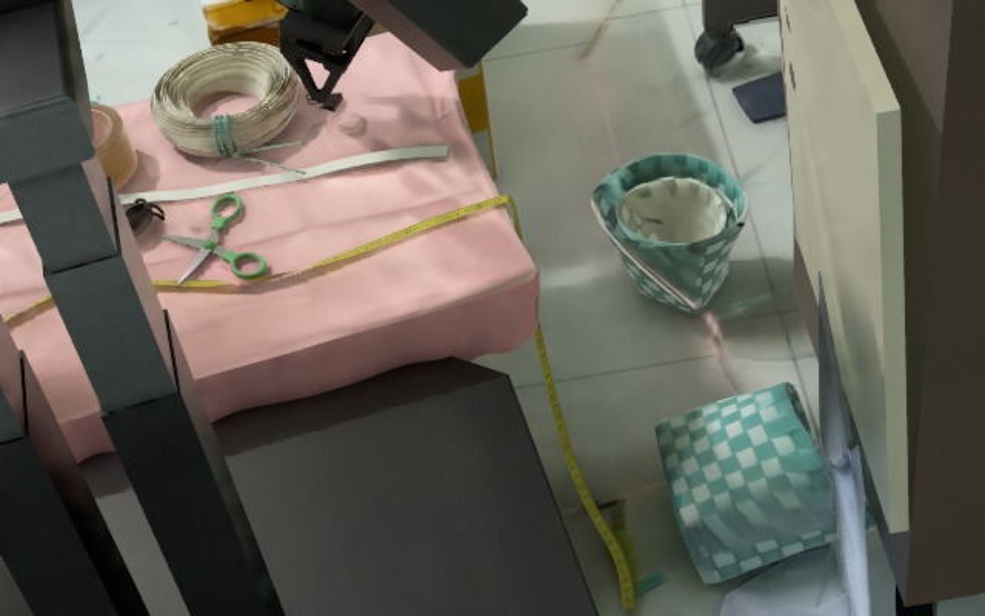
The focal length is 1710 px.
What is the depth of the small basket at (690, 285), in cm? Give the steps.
Real size: about 15.9 cm
Edge pixels: (592, 195), (732, 248)
Apparent size = sqrt((732 - 592)^2 + (248 - 195)^2) = 150 px
Depth = focal length * real size / apparent size = 1710 * 15.9 / 150 = 181.3 cm
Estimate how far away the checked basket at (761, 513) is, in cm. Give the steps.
Real size: about 15.6 cm
Edge pixels: (722, 400), (775, 560)
Apparent size = sqrt((775 - 722)^2 + (560 - 400)^2) = 169 px
Depth = focal length * real size / apparent size = 1710 * 15.6 / 169 = 157.8 cm
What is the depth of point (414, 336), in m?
1.502
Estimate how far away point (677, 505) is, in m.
1.564
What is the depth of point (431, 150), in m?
1.642
